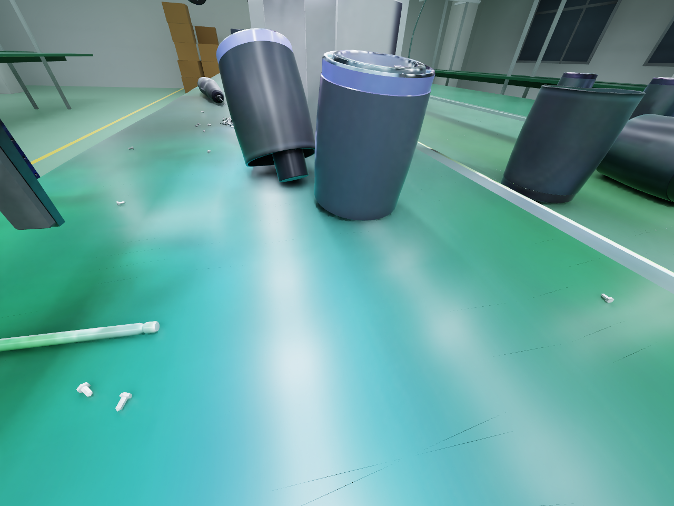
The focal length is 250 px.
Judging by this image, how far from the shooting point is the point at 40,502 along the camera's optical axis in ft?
0.218

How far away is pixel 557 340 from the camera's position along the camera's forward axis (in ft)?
0.369

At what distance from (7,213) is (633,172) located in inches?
18.76

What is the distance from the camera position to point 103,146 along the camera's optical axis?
12.16 inches

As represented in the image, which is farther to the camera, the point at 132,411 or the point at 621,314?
the point at 621,314

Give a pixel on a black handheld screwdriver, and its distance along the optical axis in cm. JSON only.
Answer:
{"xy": [203, 85], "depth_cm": 66.3}

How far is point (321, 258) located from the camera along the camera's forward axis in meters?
0.152

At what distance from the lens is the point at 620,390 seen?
0.315ft

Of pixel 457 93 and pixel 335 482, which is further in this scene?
pixel 457 93

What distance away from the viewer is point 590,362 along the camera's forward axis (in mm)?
104

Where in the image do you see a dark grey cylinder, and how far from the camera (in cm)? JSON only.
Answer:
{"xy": [279, 103], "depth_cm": 20.3}

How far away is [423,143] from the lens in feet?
1.361

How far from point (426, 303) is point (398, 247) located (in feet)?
0.155

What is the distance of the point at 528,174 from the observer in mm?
239

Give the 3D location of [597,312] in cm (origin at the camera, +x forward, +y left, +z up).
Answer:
(12.7, -13.0, -3.0)

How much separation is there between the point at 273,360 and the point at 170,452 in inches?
1.52

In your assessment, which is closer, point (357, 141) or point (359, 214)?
point (357, 141)

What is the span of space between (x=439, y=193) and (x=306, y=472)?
0.743 ft

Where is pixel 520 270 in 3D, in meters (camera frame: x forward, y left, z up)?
(0.151, -0.109, -0.010)
